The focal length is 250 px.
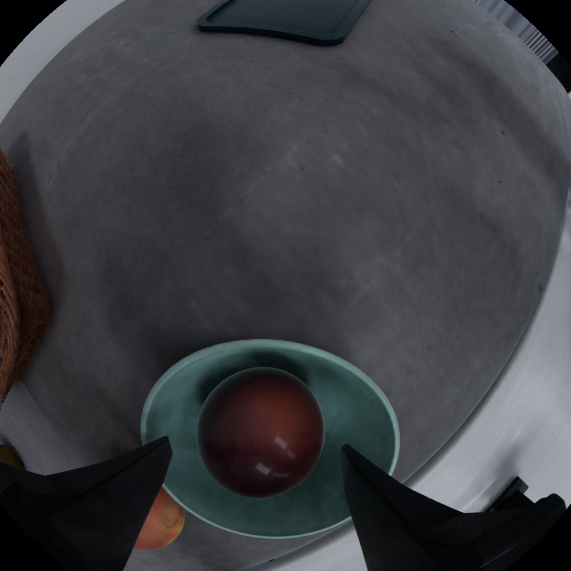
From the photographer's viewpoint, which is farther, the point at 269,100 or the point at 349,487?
the point at 269,100

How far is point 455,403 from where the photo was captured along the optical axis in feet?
0.478

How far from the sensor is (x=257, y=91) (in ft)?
0.496

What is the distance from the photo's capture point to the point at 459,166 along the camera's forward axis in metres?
0.150

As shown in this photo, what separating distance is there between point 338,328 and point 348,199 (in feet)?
0.269

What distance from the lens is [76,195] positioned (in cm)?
15.0

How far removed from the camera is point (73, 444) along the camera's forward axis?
145mm

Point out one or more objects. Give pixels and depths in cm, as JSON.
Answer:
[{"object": "dark red fruit", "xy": [257, 423], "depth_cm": 8.6}]

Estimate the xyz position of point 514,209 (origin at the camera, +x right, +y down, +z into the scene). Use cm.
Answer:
(20.8, -6.9, 14.9)

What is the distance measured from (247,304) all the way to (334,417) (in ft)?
0.288

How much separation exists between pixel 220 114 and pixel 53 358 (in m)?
0.252

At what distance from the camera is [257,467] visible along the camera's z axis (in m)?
0.078

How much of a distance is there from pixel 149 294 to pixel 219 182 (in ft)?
0.287

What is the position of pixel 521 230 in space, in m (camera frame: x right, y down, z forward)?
(0.215, -0.051, 0.149)

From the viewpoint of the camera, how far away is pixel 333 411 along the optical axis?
134 millimetres

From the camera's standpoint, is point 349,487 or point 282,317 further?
point 282,317

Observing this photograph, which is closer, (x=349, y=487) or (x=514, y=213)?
(x=349, y=487)

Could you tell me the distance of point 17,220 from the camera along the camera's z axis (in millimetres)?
136
